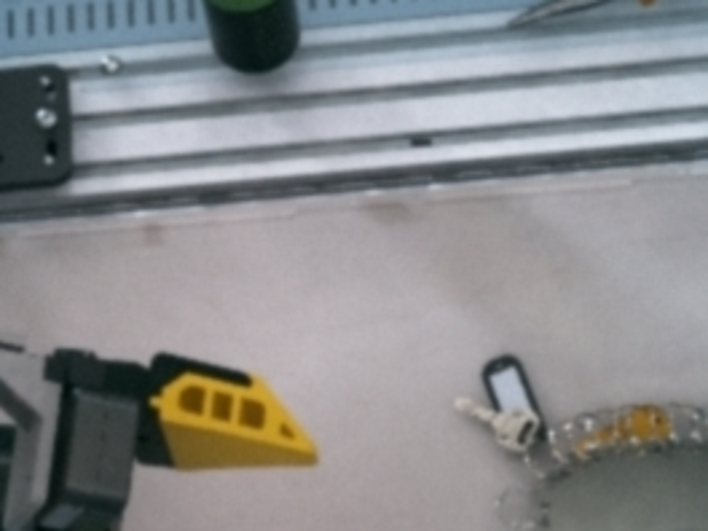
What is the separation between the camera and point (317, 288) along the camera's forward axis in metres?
1.237

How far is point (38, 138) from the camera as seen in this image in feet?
4.156

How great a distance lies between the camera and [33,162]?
49.65 inches

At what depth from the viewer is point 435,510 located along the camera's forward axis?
1.182 metres

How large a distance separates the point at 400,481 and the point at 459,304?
0.335ft

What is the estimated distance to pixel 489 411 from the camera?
1.196 metres

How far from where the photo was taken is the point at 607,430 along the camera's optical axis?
1.185m

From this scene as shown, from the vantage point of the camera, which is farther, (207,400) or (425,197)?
(425,197)

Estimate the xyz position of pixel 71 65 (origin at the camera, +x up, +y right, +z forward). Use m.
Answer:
(0.110, -0.156, 1.301)

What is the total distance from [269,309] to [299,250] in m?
0.037

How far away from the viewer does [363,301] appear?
1232mm

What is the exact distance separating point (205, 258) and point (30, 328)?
9.9 cm

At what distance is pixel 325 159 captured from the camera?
1.268 meters

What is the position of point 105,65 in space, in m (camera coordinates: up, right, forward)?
(0.109, -0.136, 1.291)

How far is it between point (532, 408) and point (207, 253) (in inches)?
7.62

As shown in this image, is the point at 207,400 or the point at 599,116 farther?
the point at 599,116
